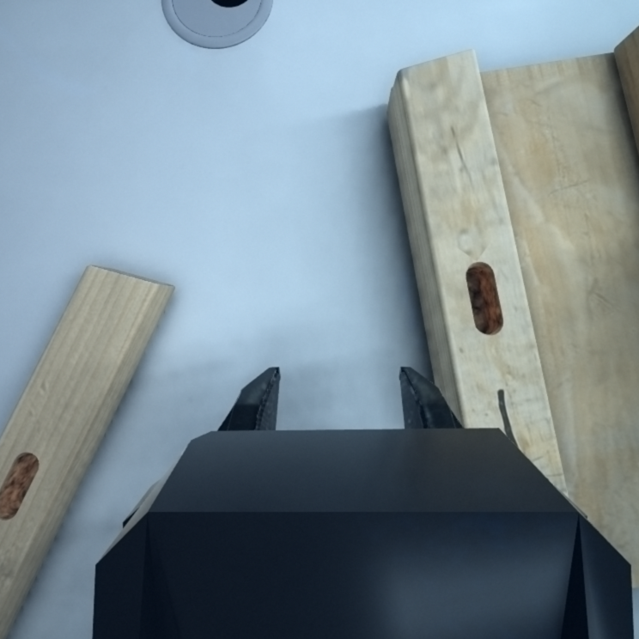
Measure the sideways offset of point [489, 358] from the jaws.
A. left 5.9 centimeters B. right 5.9 centimeters
B. right 5.9 centimeters

Estimate the straight-line distance from the gripper tips to the slotted wooden plank at [88, 390].
A. 3.6 centimeters B. 6.5 centimeters C. 20.9 centimeters D. 11.7 centimeters
D. 11.7 centimeters

lateral offset of point [397, 44] from the gripper fingers?
A. left 3.2 centimeters B. right 3.2 centimeters
B. right 3.2 centimeters

Which direction and how far sideways to align the fingertips with point [495, 29]?
A. right 8.4 centimeters B. left 8.4 centimeters
A. right 8.4 centimeters

